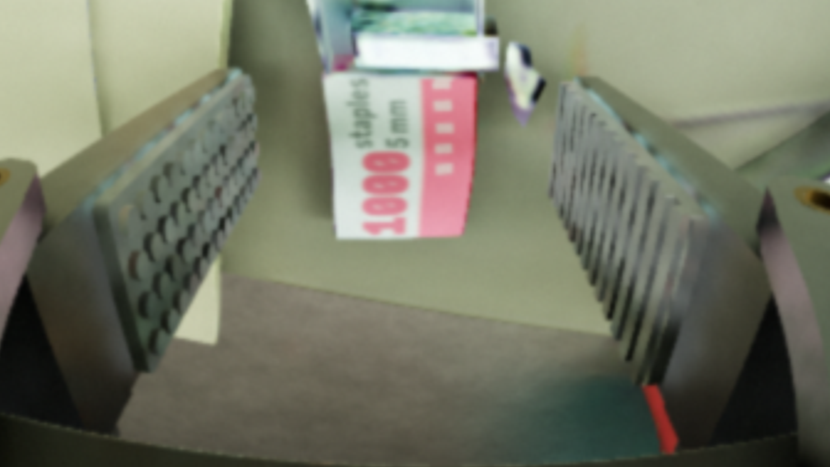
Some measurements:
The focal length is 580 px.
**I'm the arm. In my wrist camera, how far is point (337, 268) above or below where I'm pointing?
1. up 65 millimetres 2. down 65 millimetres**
2

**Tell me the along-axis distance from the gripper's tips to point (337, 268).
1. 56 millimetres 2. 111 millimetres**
1

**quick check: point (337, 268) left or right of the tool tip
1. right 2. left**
2

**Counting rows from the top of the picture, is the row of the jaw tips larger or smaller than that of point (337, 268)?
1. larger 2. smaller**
2

